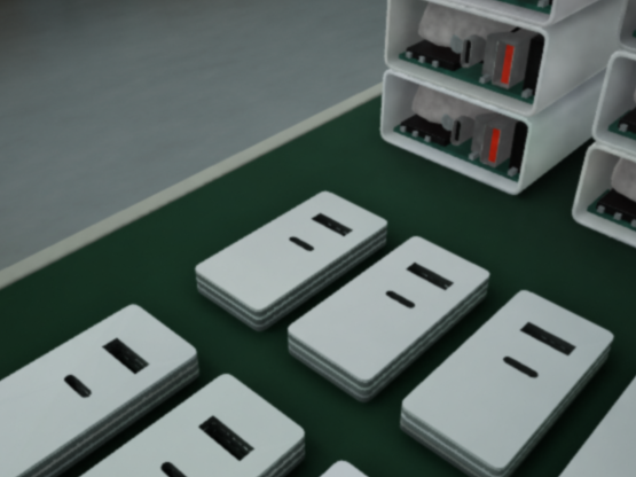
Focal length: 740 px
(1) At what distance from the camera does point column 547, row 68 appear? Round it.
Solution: Approx. 20 centimetres.
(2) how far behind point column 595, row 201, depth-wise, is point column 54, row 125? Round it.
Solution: Approx. 161 centimetres.
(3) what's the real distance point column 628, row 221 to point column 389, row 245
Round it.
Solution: Approx. 7 centimetres.
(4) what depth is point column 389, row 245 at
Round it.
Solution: Approx. 20 centimetres.
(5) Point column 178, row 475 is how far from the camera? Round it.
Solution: Approx. 14 centimetres.
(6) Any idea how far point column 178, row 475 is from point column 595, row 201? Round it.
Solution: Approx. 14 centimetres.
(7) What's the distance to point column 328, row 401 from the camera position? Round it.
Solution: Approx. 16 centimetres.
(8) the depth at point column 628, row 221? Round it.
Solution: Approx. 20 centimetres.
